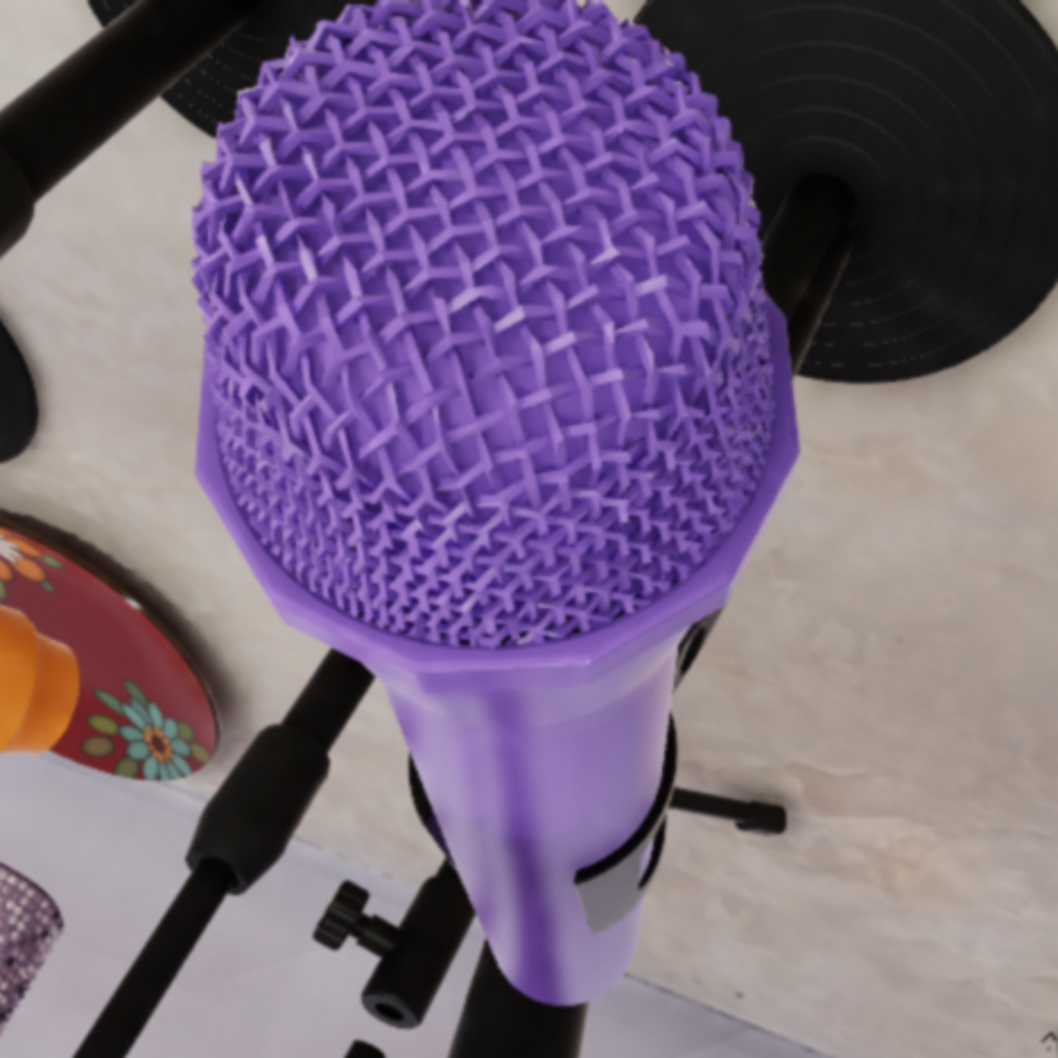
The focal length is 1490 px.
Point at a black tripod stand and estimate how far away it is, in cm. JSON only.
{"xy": [439, 907], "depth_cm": 41.8}
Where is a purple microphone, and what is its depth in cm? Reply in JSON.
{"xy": [473, 213], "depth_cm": 9.8}
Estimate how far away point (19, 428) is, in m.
0.537
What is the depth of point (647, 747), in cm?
17.3
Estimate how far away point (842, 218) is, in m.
0.331
